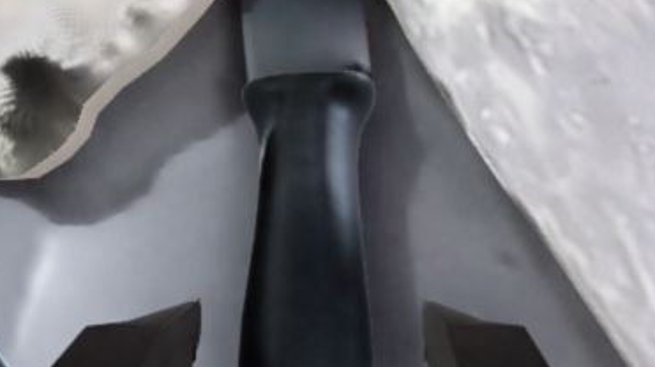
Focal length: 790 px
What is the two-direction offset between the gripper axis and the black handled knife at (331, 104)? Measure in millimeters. right 4 millimetres; up 40 millimetres
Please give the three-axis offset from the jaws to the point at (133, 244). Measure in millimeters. left 44 millimetres; up 5 millimetres; forward 37 millimetres
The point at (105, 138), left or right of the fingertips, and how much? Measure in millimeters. left 54 millimetres
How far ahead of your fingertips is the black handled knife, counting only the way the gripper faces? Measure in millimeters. about 24 millimetres
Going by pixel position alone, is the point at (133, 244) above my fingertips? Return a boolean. true
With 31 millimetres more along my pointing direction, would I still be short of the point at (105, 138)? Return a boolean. true
